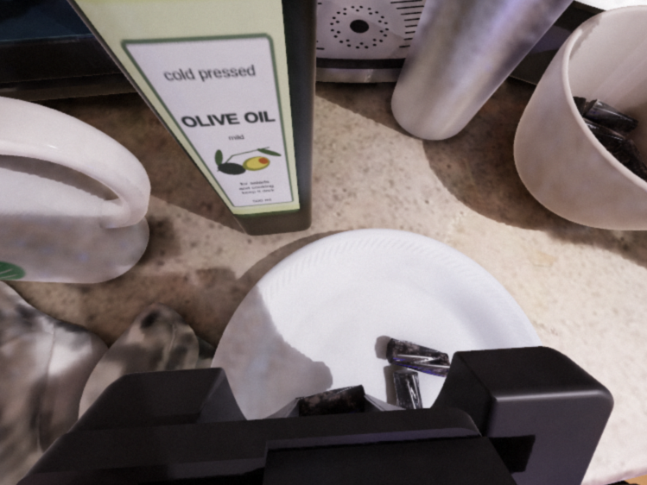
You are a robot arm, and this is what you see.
depth margin point (585,118) over point (80,343)	2 in
point (203,265)–point (214,143) distance	5 in
depth offset point (626,242) relative to point (136,218)	3 in
camera proximity point (203,265) vs point (214,143)	point (214,143)
point (272,330) camera depth	7 in
dist point (136,218) to point (585,118)	14 in
